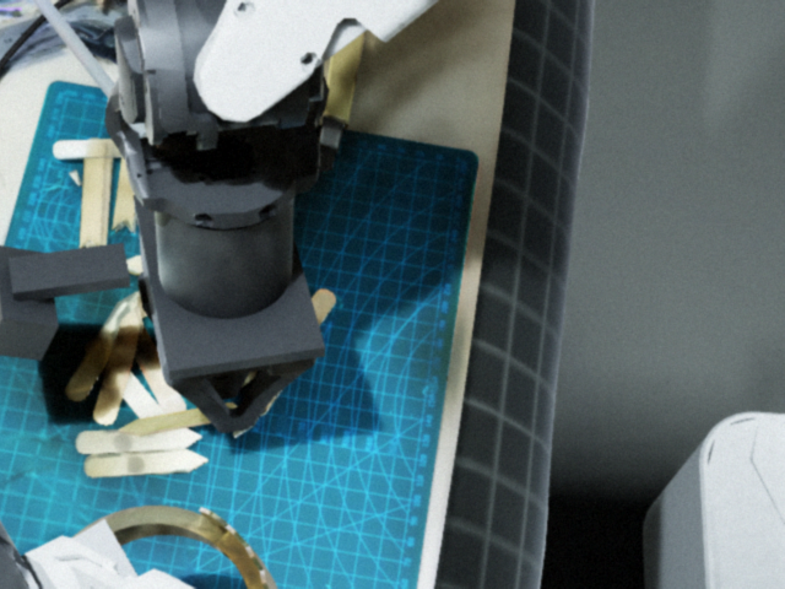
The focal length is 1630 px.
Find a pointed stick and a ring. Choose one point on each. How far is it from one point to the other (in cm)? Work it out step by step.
Pointed stick: pixel (135, 464), depth ≈ 76.4 cm
Ring: pixel (125, 527), depth ≈ 63.4 cm
Difference in the image plane ≈ 1.5 cm
Depth difference = 76.4 − 63.4 = 13.0 cm
Total distance = √(difference in the image plane² + depth difference²) = √(1.5² + 13.0²) = 13.1 cm
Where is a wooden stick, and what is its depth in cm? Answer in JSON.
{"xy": [188, 415], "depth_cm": 77.2}
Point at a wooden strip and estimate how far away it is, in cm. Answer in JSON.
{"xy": [90, 152], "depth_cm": 82.8}
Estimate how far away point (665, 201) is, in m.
1.681
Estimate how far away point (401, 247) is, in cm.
82.4
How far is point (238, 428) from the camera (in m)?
0.763
